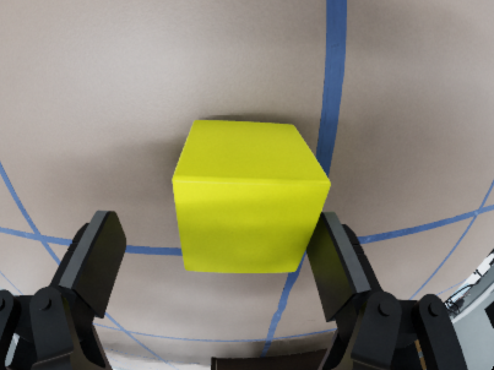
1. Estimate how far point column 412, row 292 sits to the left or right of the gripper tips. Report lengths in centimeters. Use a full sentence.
The sideways correction needed to align the end effector with point column 412, row 292 is 29.5 cm right.
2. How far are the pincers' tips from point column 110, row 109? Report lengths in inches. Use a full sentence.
Distance from the claw tips to point column 110, row 109 is estimated at 3.0 in.
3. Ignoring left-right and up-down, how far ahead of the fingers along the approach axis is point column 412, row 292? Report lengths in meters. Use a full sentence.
The along-axis distance from the fingertips to point column 412, row 292 works out to 0.031 m.
